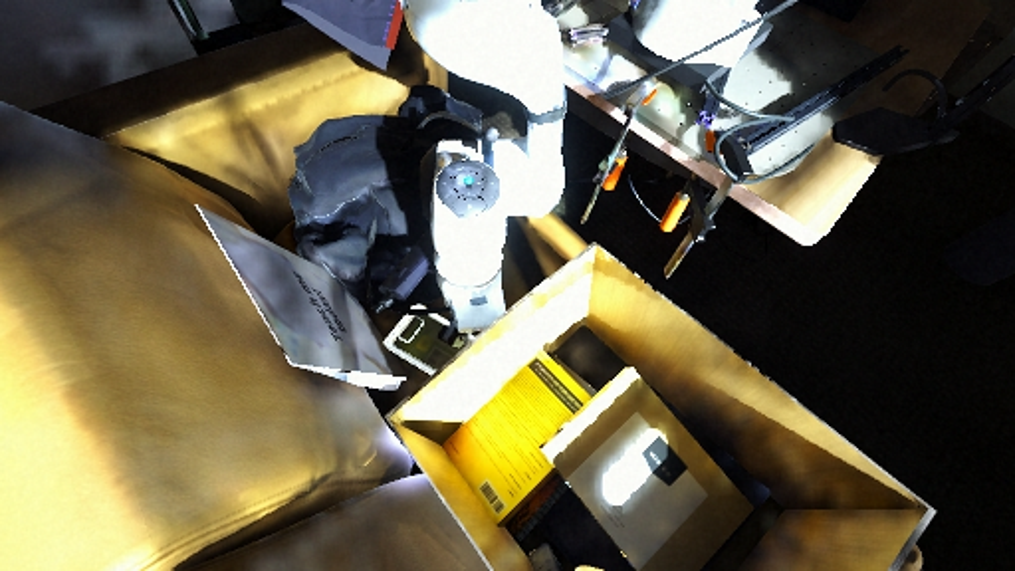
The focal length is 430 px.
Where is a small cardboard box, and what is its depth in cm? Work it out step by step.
Position in the image: (661, 526)
Opposite edges: (599, 523), (695, 440)
Size in pixels = √((695 - 599)² + (523 - 440)²) = 127 px
True size ≈ 16.1 cm
Depth = focal length · true size / size in pixels = 430 · 16.1 / 127 = 54.5 cm
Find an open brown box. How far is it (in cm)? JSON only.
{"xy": [682, 363], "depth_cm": 54.0}
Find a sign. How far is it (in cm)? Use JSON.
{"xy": [345, 345], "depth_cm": 55.5}
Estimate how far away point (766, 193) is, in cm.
55.7
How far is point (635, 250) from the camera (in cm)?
142.1
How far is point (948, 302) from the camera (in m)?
1.429
